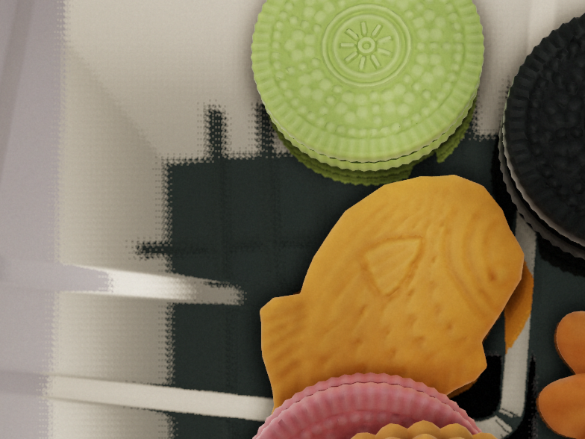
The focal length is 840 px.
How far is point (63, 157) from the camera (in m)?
0.168
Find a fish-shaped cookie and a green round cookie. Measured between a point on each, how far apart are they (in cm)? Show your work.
Fish-shaped cookie: pixel (430, 277), depth ≈ 13.8 cm
Green round cookie: pixel (395, 63), depth ≈ 15.8 cm
Difference in the image plane ≈ 4.1 cm
Depth difference = 15.8 − 13.8 = 2.0 cm
Straight-line distance = √(difference in the image plane² + depth difference²) = √(4.1² + 2.0²) = 4.6 cm
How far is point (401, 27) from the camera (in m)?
0.159
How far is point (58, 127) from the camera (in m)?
0.169
